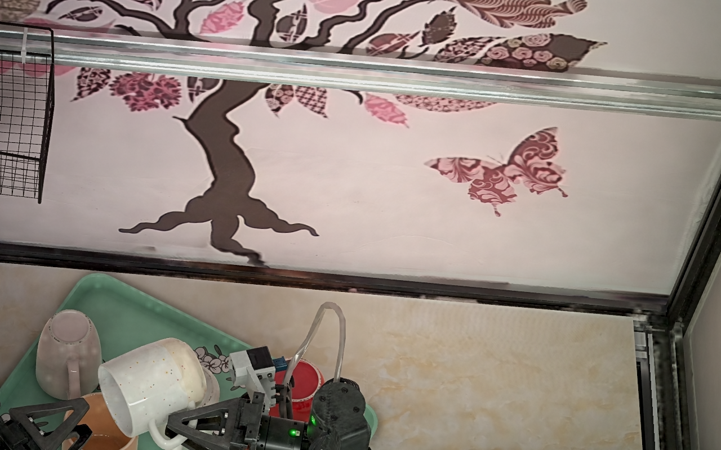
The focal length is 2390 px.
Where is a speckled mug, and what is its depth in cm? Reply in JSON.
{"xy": [175, 382], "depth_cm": 261.5}
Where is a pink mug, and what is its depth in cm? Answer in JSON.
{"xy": [65, 341], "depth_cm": 287.4}
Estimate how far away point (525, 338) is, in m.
3.08
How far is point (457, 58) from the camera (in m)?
2.80
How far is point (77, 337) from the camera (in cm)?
288.0
